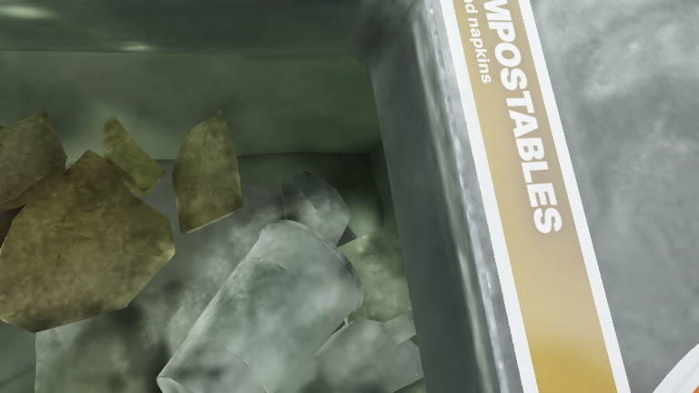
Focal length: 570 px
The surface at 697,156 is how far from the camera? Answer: About 188 mm.
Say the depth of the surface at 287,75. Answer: About 388 mm.
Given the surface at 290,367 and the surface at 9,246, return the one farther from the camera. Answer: The surface at 290,367.
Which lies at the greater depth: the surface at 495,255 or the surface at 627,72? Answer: The surface at 627,72.
